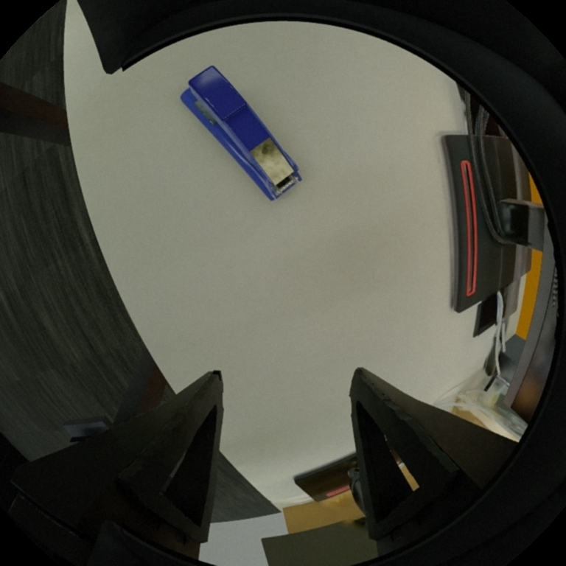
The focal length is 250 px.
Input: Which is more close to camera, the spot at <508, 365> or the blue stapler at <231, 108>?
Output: blue stapler at <231, 108>
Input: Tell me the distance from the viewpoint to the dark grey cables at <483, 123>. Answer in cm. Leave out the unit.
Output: 19.9
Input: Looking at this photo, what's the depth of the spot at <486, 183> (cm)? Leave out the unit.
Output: 21.6
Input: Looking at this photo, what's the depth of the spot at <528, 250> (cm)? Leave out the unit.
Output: 27.6
